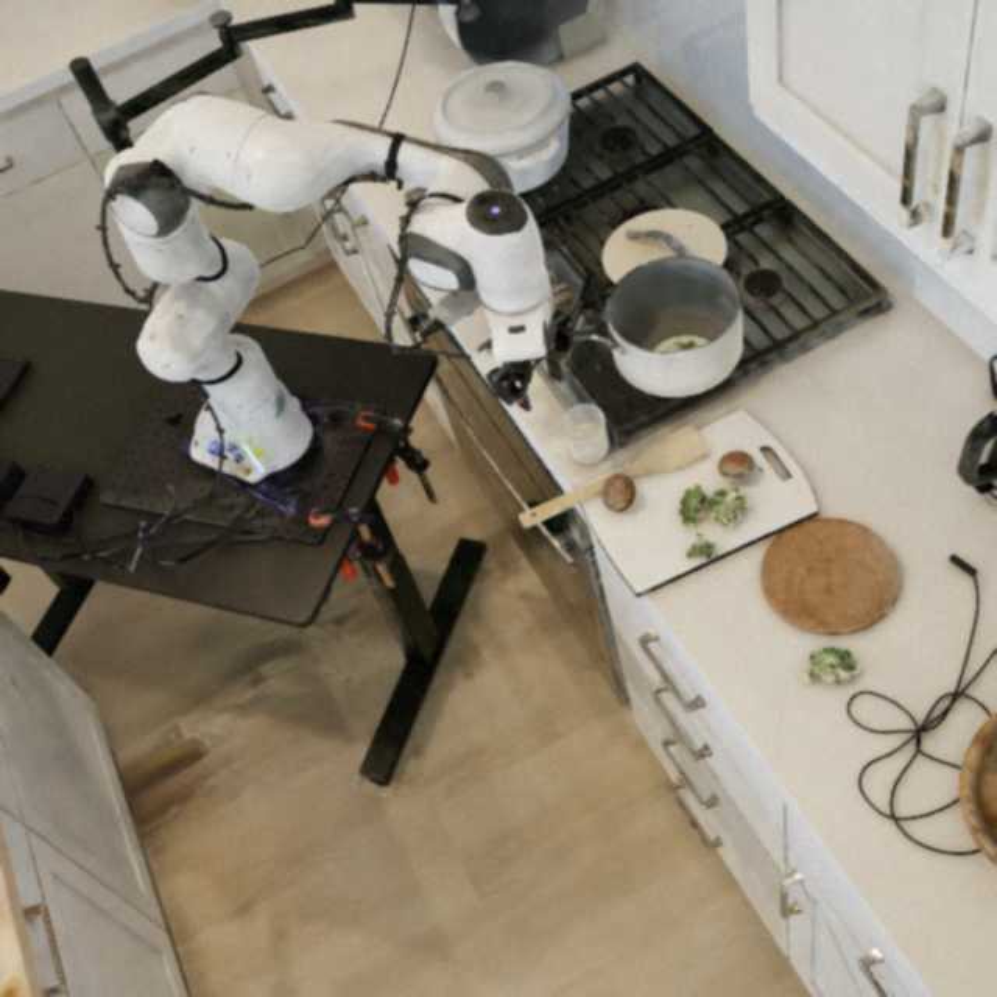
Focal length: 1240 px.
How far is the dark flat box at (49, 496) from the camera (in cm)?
224.6
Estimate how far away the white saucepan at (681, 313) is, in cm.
185.2
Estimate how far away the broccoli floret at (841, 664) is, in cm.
153.7
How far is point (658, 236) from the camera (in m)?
2.009
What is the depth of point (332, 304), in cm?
358.7
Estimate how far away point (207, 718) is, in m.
2.847
